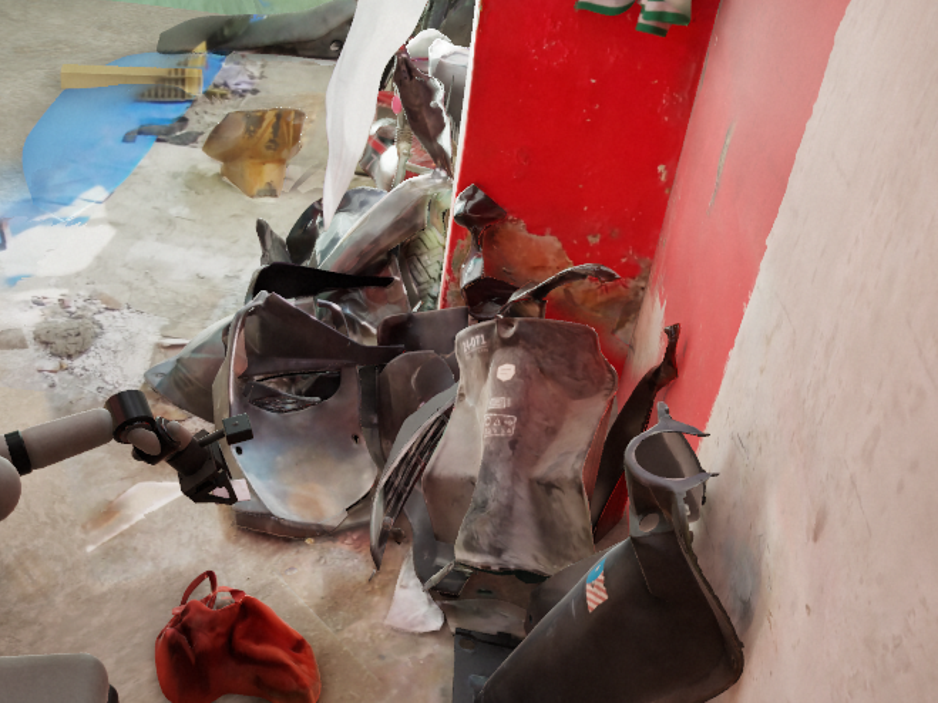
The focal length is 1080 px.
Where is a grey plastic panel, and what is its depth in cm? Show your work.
Pixel: (488, 476)
Edge pixels: (499, 574), (536, 317)
Size in the image = √((536 - 499)² + (574 - 317)²) = 260 px
Real size ≈ 42.6 cm
Distance from the camera = focal length · real size / size in the image = 1080 · 42.6 / 260 = 177.0 cm
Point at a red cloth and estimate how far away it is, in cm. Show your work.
Pixel: (245, 648)
Edge pixels: (157, 636), (302, 636)
Size in the image = 302 - 157 = 145 px
Real size ≈ 22.3 cm
Distance from the camera = focal length · real size / size in the image = 1080 · 22.3 / 145 = 166.1 cm
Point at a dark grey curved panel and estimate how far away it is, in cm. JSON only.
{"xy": [581, 615], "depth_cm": 146.3}
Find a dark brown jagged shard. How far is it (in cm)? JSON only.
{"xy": [416, 104], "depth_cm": 230.2}
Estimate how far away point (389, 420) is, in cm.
211.0
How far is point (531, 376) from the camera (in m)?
1.792
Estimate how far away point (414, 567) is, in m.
1.832
